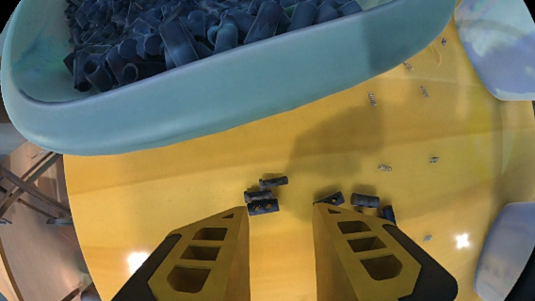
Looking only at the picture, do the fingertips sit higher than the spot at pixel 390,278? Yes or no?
yes
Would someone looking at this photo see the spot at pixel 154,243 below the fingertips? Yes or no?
yes
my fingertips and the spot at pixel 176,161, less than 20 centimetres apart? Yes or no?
yes
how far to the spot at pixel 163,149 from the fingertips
3.4 inches
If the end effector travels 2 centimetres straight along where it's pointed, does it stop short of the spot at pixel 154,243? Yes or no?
no
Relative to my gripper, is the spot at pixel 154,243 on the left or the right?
left
